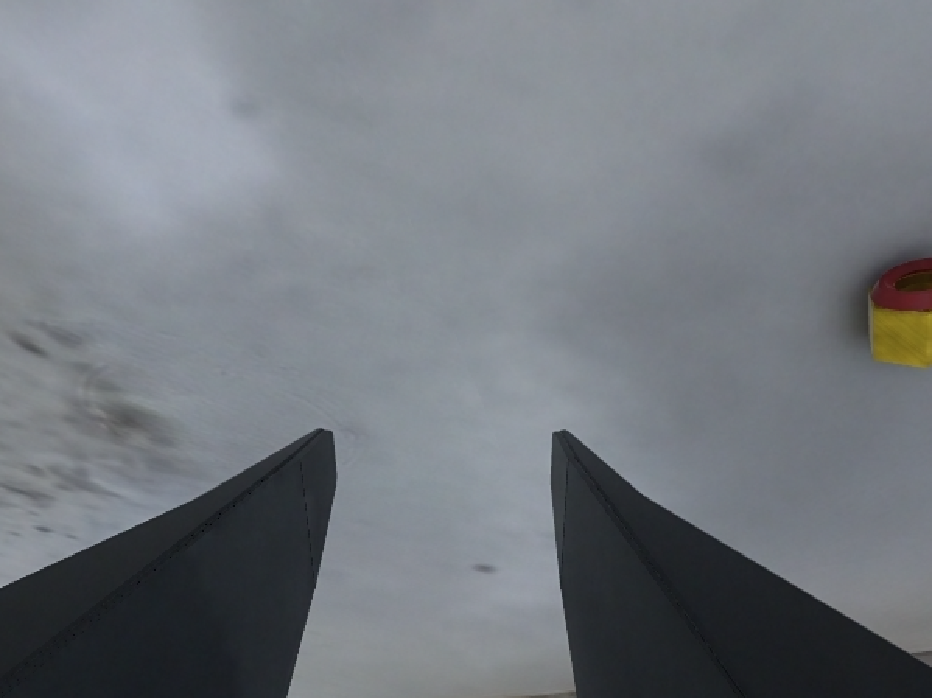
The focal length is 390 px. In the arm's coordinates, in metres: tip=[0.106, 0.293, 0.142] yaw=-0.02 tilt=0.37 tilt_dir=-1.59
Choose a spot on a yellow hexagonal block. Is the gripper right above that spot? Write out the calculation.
Yellow hexagonal block: at (903, 299)
Where the gripper would land: (458, 331)
Gap right in the image ≈ 0.133 m
Gap up in the image ≈ 0.018 m
Image right, in the arm's axes = (cos(yaw), sin(yaw)) = (cos(-0.02), sin(-0.02)) = (1.000, -0.020)
Image up, in the arm's axes = (-sin(yaw), cos(yaw)) = (0.020, 1.000)
Move = gap right × image right + gap up × image up = 0.133 × (1.000, -0.020) + 0.018 × (0.020, 1.000) = (0.133, 0.015) m
Target = tip + move = (0.106, 0.293) + (0.133, 0.015) = (0.239, 0.308) m
Distance to move = √(0.133² + 0.015²) = 0.134 m
Lined up (within 0.02 m)? 0.134 ≥ 0.02, so no
